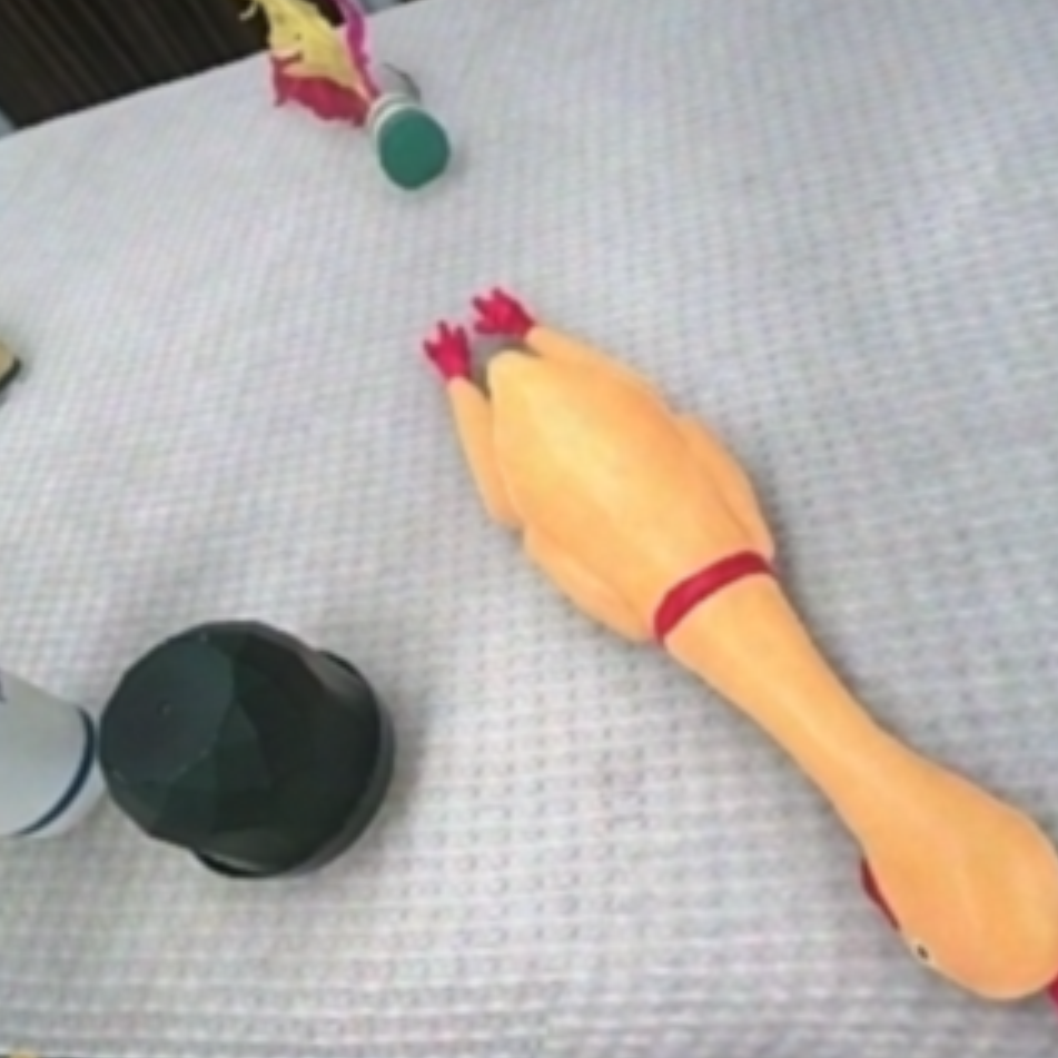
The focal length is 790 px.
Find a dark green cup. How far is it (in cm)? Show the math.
Pixel: (205, 749)
Opposite edges: (117, 684), (357, 804)
Size in pixels = sqrt((357 - 117)**2 + (804 - 684)**2) = 268 px
True size ~ 8.2 cm
Distance = focal length * true size / size in pixels = 790 * 8.2 / 268 = 24.2 cm
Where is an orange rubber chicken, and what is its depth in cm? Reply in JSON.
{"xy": [562, 415], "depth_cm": 25.9}
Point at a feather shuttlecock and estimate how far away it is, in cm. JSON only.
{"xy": [342, 78], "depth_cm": 45.8}
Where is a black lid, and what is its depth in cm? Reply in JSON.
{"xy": [358, 822], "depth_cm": 26.7}
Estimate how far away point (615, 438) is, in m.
0.255
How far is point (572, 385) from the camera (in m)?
0.262
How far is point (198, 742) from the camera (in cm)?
22.5
